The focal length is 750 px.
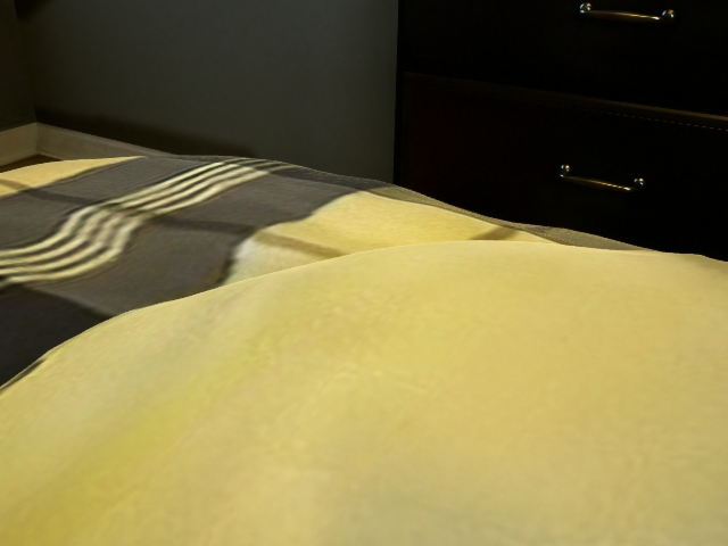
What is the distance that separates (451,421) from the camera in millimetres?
145

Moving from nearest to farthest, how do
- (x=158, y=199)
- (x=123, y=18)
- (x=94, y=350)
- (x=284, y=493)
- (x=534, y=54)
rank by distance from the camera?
(x=284, y=493)
(x=94, y=350)
(x=158, y=199)
(x=534, y=54)
(x=123, y=18)

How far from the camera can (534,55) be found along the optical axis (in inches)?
37.97

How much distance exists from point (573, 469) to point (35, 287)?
0.230 meters

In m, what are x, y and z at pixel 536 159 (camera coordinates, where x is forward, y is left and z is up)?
(1.019, -0.233, 0.153)

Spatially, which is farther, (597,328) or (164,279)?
(164,279)

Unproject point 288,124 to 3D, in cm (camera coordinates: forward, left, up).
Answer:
(184.9, 18.6, 36.5)

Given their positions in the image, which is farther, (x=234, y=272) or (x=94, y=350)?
(x=234, y=272)

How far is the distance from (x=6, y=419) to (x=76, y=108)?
2.268 meters

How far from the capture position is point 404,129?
43.64 inches

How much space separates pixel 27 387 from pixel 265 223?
151 millimetres

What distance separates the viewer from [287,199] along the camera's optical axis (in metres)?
0.354

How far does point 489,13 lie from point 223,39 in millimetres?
1043

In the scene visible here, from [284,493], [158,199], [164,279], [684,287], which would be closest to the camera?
[284,493]

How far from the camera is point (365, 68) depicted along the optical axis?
1675 mm

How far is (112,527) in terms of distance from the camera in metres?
0.142

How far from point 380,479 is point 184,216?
0.230m

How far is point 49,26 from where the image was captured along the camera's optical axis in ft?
7.103

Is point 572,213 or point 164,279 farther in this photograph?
point 572,213

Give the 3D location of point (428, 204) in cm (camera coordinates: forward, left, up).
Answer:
(35.4, -3.0, 3.2)

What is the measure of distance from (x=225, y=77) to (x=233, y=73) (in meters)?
0.031

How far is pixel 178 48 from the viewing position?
1.941 m

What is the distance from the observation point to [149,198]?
0.368 m
